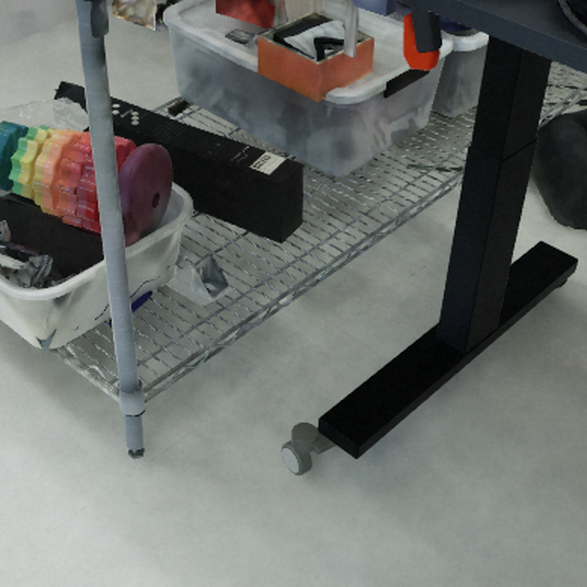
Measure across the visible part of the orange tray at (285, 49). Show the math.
Real size ≈ 17.0 cm
Opposite edges: (268, 31), (363, 77)
Apparent size = √((363 - 268)² + (77 - 31)²) = 106 px
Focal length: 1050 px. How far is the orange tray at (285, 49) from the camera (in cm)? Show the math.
Depth = focal length · real size / apparent size = 1050 · 17.0 / 106 = 168.4 cm
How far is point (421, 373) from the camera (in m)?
1.440
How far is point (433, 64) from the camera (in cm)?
111.1
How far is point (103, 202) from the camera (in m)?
1.172
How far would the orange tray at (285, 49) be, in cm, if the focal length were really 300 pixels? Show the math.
Depth = focal length · real size / apparent size = 300 · 17.0 / 106 = 48.1 cm
